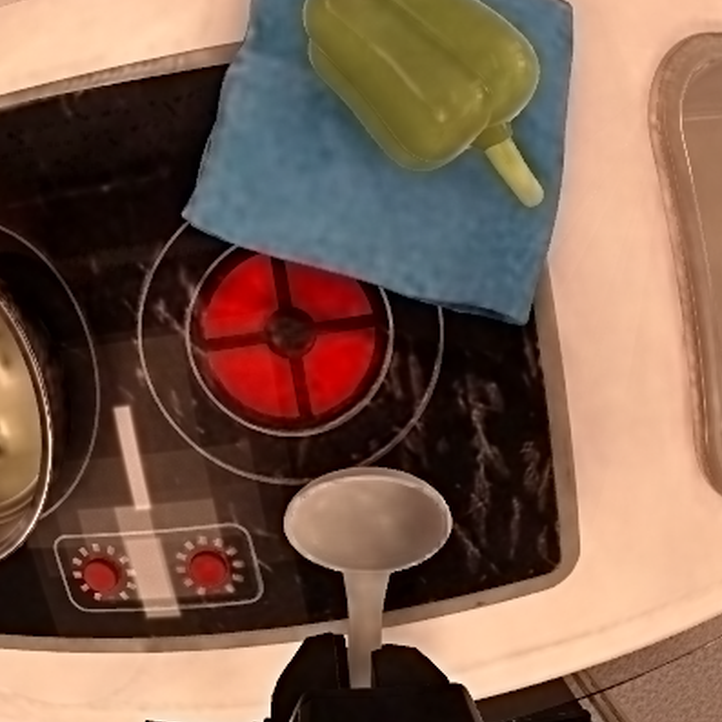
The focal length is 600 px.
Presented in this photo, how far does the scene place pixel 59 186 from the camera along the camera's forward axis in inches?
6.52

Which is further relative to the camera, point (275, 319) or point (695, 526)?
point (695, 526)

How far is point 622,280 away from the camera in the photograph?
0.188 meters

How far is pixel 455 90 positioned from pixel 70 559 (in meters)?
0.183

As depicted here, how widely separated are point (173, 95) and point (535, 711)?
236 millimetres

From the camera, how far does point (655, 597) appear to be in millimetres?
204

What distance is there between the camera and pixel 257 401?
178mm

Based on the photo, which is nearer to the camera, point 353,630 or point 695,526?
point 353,630

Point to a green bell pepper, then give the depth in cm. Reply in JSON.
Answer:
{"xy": [391, 75], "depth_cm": 12.8}

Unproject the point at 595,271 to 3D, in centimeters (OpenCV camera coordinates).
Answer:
(7.7, -2.7, 18.7)

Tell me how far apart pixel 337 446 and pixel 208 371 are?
0.146ft

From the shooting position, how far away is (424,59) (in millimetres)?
125

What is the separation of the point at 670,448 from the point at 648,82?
13.0 centimetres

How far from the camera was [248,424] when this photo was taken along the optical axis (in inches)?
7.05

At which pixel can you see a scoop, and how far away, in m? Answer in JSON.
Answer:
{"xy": [386, 517], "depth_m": 0.158}

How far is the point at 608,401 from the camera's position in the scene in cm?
19.2

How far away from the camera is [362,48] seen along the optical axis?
130mm

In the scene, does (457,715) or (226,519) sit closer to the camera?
(457,715)

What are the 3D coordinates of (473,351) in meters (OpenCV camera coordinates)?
(0.034, -0.002, 0.182)
